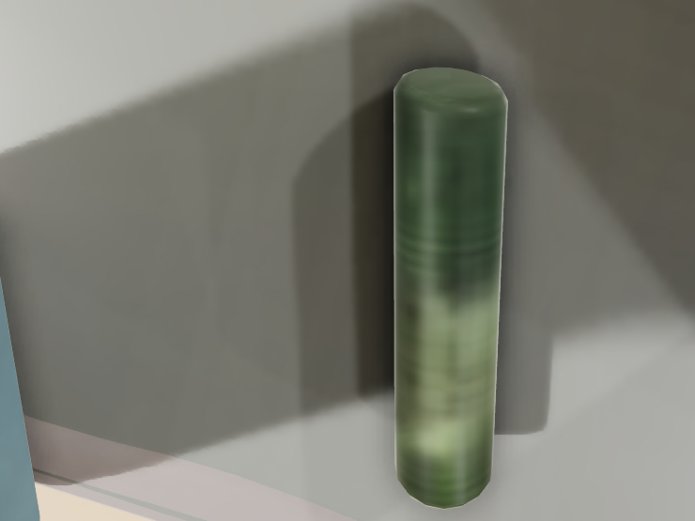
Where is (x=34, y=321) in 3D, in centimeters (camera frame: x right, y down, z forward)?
(-2.6, 0.5, 8.0)

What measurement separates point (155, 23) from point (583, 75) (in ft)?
0.106

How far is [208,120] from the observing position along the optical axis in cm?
7.2

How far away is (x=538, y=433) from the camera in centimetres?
8.1

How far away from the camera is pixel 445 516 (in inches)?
3.35

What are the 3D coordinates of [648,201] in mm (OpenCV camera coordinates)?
(24, -5, 72)

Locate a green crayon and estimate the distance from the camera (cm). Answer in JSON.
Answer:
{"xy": [456, 443], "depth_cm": 7.2}

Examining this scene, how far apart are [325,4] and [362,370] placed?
0.031 metres

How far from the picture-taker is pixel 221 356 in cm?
8.0

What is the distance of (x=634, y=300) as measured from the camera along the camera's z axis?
0.075 metres

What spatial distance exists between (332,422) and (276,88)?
0.030 m

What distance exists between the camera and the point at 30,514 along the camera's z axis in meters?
0.080

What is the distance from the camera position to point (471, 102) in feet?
0.204

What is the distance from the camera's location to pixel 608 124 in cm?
6.9
